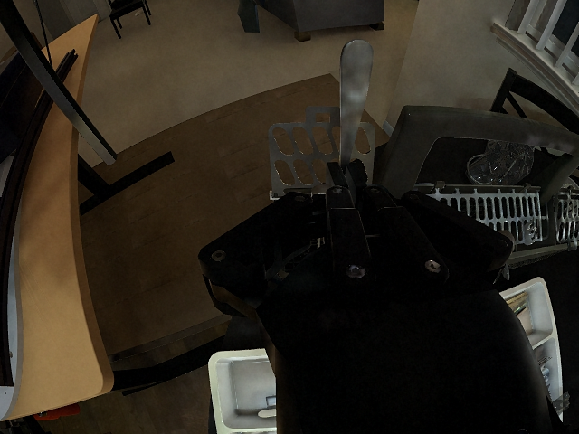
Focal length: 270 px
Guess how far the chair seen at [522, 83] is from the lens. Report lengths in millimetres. 408 millimetres
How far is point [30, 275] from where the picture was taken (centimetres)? 21.2 centimetres
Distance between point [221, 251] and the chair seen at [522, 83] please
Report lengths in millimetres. 730 millimetres
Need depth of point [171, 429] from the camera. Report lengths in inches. 31.6 inches
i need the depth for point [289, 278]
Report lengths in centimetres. 8.5 centimetres
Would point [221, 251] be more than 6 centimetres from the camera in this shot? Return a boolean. True
